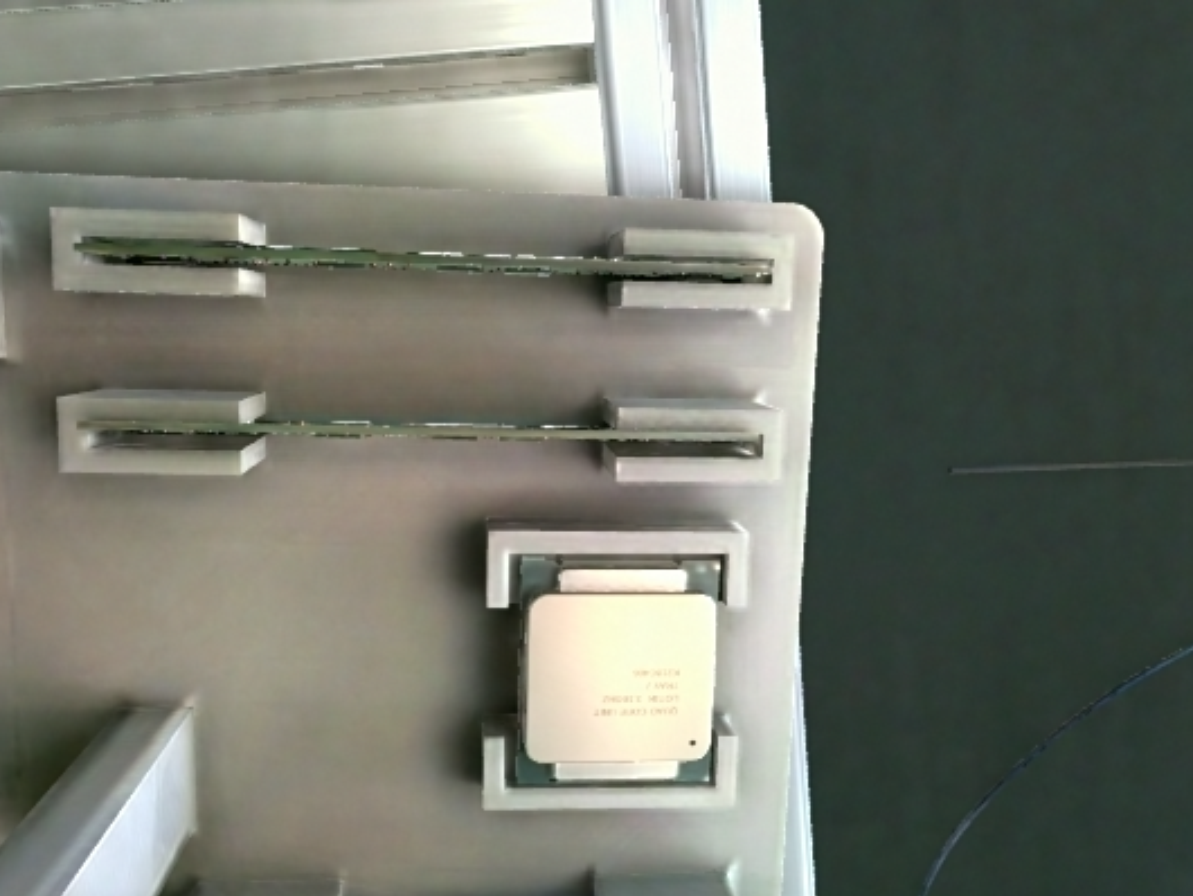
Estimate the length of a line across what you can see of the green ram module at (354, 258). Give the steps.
Real size ≈ 13.3 cm
Opposite edges: (74, 250), (771, 272)
Size in pixels = sqrt((771 - 74)^2 + (272 - 250)^2) = 697 px
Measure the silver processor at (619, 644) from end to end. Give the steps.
Real size ≈ 5.1 cm
Opposite edges: (619, 558), (619, 781)
Size in pixels = 781 - 558 = 223 px
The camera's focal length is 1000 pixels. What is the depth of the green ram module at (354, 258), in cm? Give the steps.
Distance from the camera = focal length * real size / size in pixels = 1000 * 13.3 / 697 = 19.1 cm
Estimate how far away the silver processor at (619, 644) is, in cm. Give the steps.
Distance from the camera = focal length * real size / size in pixels = 1000 * 5.1 / 223 = 22.9 cm
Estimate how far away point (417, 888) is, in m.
0.242
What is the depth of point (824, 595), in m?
1.128
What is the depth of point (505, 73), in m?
0.236
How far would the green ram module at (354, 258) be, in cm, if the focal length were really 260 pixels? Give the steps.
Distance from the camera = focal length * real size / size in pixels = 260 * 13.3 / 697 = 5.0 cm
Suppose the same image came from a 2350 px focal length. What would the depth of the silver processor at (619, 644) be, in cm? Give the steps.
Distance from the camera = focal length * real size / size in pixels = 2350 * 5.1 / 223 = 53.7 cm
